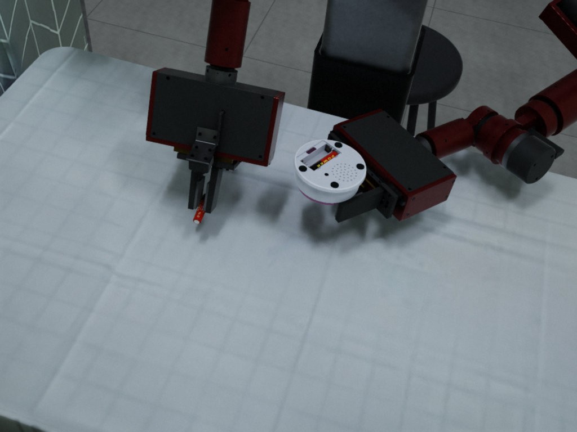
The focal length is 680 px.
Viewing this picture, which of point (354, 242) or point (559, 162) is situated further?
point (559, 162)

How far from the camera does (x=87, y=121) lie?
39.68 inches

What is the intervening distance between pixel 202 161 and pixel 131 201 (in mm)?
191

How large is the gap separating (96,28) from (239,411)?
200.8cm

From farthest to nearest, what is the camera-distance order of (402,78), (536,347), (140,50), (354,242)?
(140,50) → (402,78) → (354,242) → (536,347)

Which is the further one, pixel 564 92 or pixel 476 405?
pixel 564 92

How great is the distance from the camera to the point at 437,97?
5.275 ft

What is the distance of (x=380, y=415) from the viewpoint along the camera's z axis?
73.6 cm

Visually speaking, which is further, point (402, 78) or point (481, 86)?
point (481, 86)

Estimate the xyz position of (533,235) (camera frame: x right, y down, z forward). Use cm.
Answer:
(33.7, 2.7, 92.9)

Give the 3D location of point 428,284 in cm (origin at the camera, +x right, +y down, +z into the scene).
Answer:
(17.8, 8.8, 85.9)

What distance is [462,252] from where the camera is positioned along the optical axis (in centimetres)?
89.8

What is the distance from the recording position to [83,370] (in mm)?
743

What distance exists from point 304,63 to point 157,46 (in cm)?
52.0

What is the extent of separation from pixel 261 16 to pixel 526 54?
1.004m

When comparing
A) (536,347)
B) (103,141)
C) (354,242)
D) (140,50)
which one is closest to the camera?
(536,347)

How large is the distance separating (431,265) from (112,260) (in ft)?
1.339

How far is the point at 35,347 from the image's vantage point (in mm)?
757

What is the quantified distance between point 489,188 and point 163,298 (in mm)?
496

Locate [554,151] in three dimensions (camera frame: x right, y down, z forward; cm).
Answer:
(35.0, -8.5, 88.8)

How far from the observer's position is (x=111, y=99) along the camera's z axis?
3.426 feet

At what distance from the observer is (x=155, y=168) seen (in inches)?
37.59

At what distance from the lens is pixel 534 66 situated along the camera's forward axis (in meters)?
2.486
